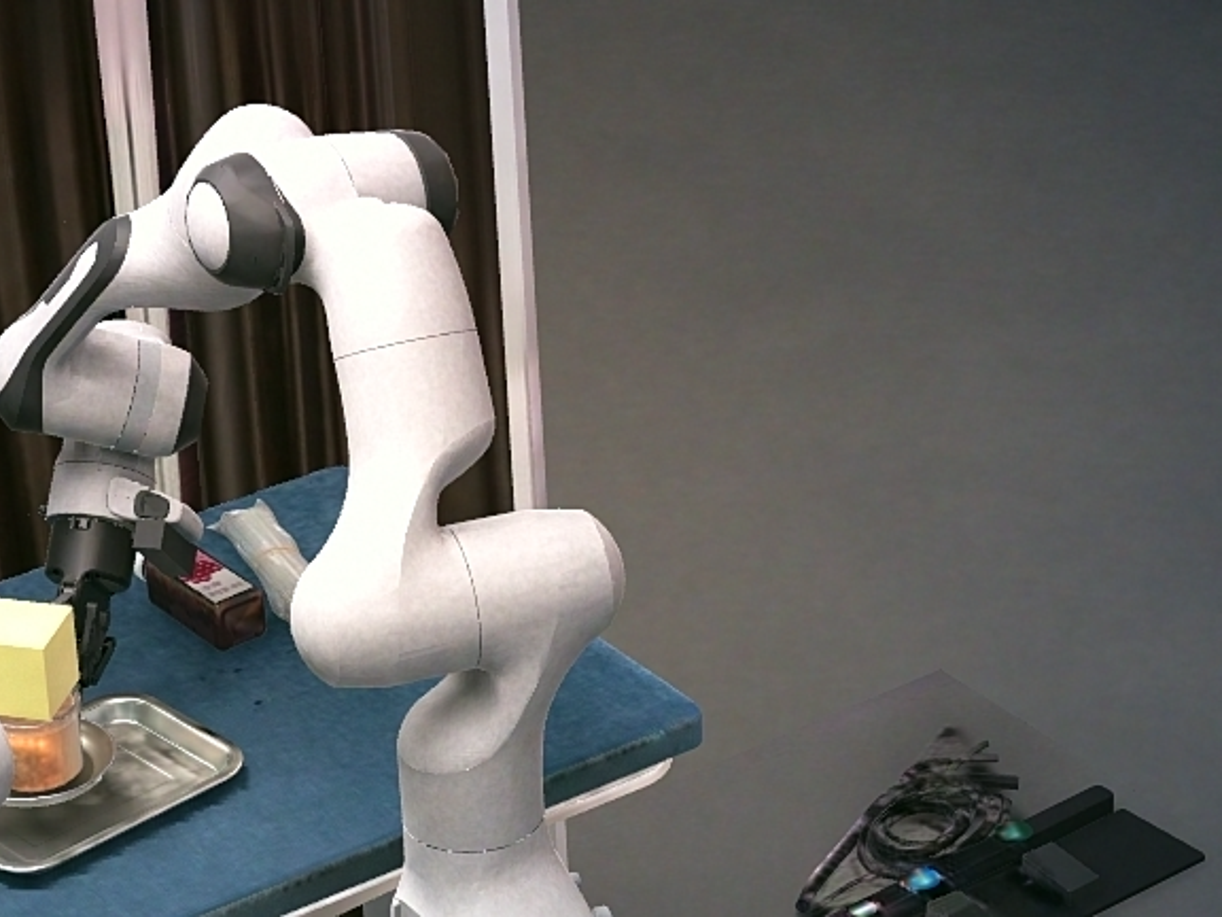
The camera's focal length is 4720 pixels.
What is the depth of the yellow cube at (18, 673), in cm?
392.0
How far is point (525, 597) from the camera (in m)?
3.52
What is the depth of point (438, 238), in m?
3.55
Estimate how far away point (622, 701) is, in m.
4.07
